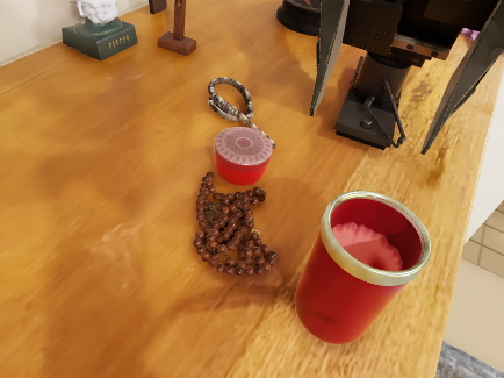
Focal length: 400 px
Question: the red candle jar, width
(a) 3.2 cm
(b) 14.5 cm
(c) 1.5 cm
(d) 6.8 cm
Answer: (d)

Question: What's the distance from my viewpoint to the black round slotted container at (307, 26)?
(a) 136.6 cm
(b) 470.1 cm
(c) 253.4 cm
(d) 73.7 cm
Answer: (d)

Question: How long would a straight line from the brown bead rosary at (210, 227) to the black round slotted container at (307, 26) be?
(a) 91.8 cm
(b) 49.8 cm
Answer: (b)

